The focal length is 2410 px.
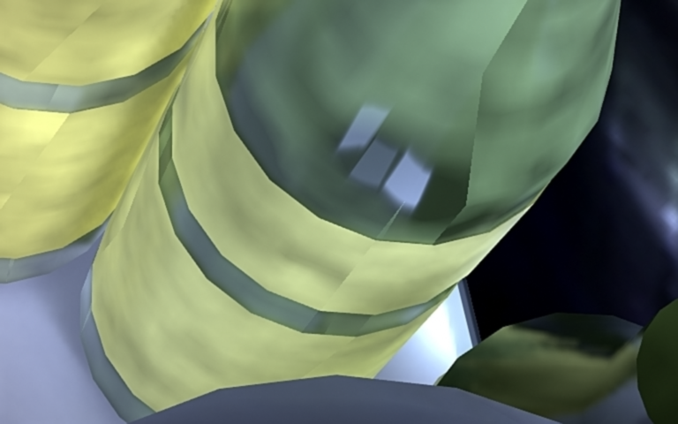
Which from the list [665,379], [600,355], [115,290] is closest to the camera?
[665,379]

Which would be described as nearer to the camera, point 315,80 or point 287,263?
point 315,80

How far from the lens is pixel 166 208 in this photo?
497mm

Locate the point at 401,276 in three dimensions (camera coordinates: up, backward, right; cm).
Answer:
(-1.3, -46.5, 1.2)

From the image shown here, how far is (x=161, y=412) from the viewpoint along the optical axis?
0.33 m

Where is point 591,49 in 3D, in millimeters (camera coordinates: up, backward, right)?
(28, -415, 43)

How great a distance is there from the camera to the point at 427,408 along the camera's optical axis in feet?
1.03

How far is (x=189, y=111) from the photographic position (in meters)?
0.47

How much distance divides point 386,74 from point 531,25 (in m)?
0.03

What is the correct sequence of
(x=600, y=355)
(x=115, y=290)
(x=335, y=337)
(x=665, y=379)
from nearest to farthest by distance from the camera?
1. (x=665, y=379)
2. (x=600, y=355)
3. (x=335, y=337)
4. (x=115, y=290)

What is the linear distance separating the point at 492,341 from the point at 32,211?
130mm

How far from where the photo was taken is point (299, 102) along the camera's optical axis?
1.396 ft

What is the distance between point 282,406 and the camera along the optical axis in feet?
1.03

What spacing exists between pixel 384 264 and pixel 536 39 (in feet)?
0.24

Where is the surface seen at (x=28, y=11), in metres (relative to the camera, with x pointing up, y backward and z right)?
(0.037, -0.448, -0.058)

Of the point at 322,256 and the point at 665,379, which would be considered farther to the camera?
the point at 322,256

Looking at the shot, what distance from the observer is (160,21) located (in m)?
0.46

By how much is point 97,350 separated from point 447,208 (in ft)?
0.54

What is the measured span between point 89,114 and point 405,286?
76 mm

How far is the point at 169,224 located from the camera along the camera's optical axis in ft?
1.63

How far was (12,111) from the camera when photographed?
19.23 inches

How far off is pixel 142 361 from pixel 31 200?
0.05 metres

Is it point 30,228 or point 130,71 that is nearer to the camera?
point 130,71
